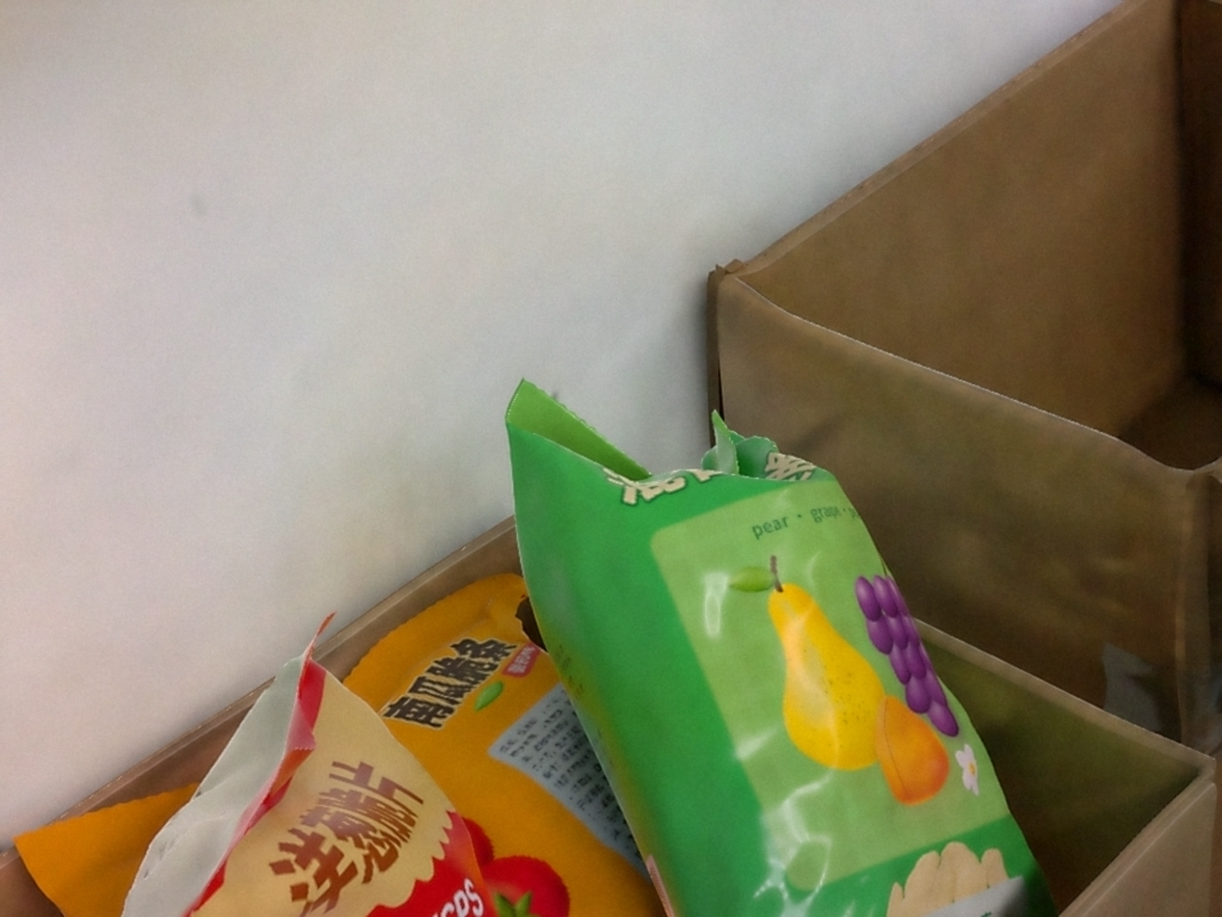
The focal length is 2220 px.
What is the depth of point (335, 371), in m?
0.567
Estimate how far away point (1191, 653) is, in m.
0.588
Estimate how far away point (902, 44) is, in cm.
70.3
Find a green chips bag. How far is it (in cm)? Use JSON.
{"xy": [861, 759], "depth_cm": 50.1}
